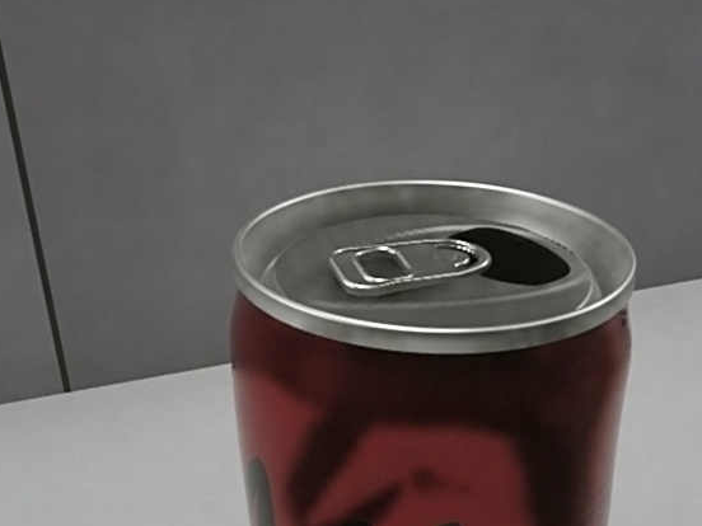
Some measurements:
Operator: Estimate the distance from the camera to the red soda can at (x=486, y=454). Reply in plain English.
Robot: About 9cm from the camera.
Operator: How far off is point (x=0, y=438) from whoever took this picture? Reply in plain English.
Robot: It's roughly 33cm from the lens.
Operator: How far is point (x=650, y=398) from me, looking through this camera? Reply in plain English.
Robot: Roughly 34cm.
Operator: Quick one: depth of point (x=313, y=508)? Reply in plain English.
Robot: About 10cm from the camera.
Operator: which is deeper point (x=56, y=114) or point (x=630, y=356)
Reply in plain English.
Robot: point (x=56, y=114)
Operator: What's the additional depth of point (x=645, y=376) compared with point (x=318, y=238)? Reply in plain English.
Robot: About 23cm further away.
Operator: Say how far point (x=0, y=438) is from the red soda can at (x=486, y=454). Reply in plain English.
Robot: I get 29cm.
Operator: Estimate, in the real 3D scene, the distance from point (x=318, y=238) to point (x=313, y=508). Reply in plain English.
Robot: approx 4cm
